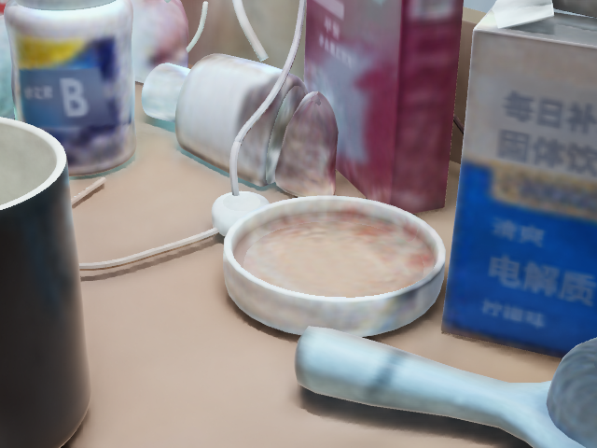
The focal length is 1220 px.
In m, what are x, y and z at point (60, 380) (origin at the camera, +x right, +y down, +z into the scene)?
(-0.081, 0.053, 0.414)

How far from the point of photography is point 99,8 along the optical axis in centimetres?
58.3

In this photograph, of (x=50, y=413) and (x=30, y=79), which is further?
(x=30, y=79)

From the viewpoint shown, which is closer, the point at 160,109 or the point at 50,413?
the point at 50,413

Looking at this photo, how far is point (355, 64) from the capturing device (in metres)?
0.589

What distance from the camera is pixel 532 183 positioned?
45.5cm

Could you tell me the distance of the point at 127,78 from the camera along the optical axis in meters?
0.611

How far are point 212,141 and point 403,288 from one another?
170 mm

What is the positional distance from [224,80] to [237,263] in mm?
145

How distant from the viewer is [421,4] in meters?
0.539

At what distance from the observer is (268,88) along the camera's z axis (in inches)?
23.57

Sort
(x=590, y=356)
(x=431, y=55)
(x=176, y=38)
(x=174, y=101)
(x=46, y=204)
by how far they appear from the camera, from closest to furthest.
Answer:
(x=46, y=204)
(x=590, y=356)
(x=431, y=55)
(x=174, y=101)
(x=176, y=38)

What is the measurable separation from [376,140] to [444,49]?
57 mm

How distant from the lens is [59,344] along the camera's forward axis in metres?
0.409

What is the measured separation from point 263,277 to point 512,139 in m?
0.125

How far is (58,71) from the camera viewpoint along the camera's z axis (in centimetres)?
58.7

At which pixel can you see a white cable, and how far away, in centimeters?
[228,203], 56.1 centimeters

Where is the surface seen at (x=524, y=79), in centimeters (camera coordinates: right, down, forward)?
(8.1, -5.2, 43.8)

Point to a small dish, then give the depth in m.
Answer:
[377,287], 0.510 m

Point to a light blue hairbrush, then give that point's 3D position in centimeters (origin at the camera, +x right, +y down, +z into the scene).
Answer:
(569, 404), at (9.1, 6.1, 41.1)
